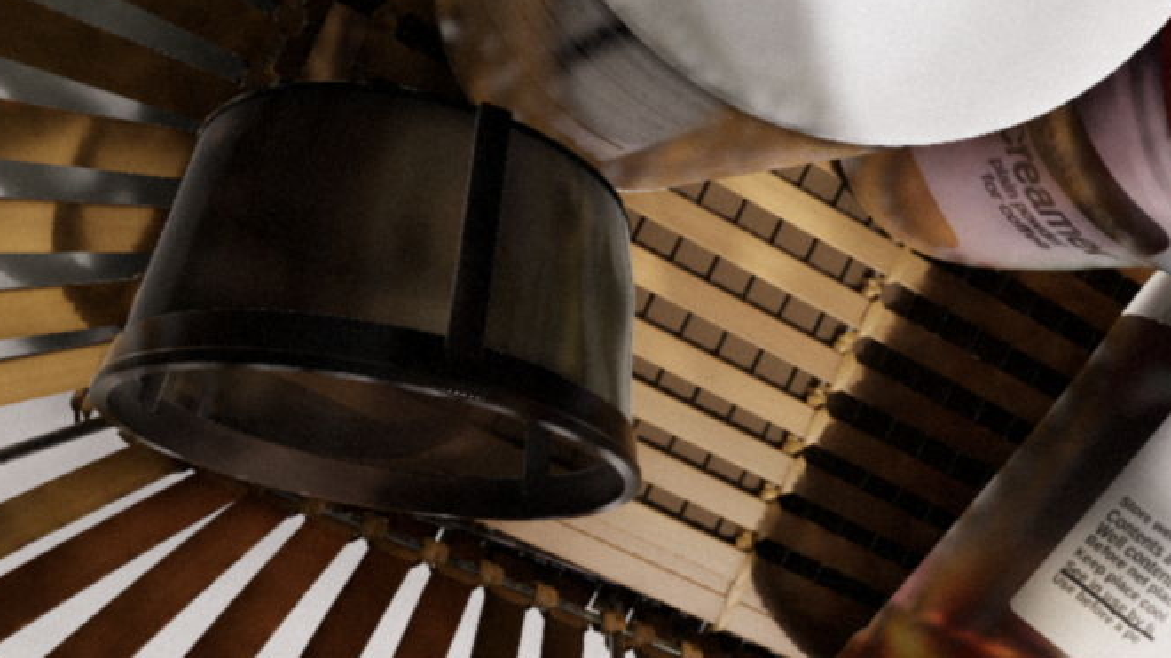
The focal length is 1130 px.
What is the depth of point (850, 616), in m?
0.28
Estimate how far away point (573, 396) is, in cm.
16.8
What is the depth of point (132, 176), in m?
0.23
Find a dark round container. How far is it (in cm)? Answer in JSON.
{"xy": [421, 334], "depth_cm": 15.5}
